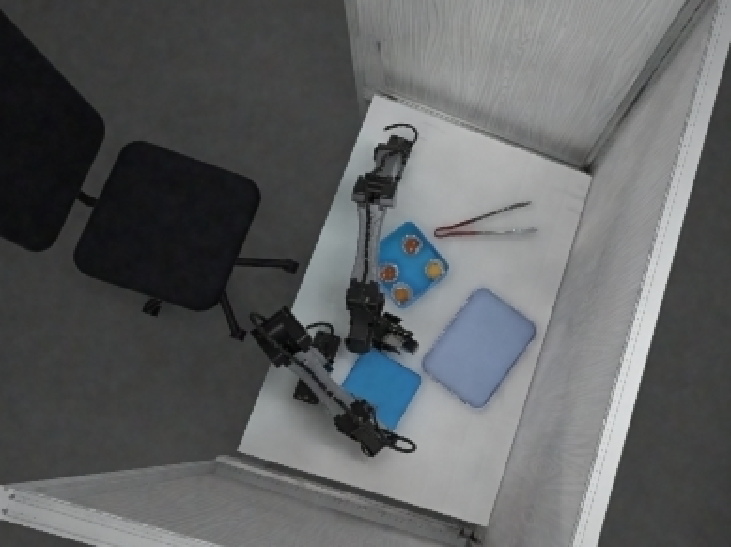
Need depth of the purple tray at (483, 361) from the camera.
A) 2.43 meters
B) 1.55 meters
B

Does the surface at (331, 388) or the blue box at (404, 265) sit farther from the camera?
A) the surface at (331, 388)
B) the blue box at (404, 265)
B

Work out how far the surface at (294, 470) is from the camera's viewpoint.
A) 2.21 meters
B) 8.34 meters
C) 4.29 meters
A

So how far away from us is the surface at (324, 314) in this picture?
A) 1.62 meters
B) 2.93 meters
A

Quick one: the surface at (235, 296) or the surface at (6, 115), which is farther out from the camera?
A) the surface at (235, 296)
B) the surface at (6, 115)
A

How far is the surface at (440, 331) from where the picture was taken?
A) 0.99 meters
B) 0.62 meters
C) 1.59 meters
C

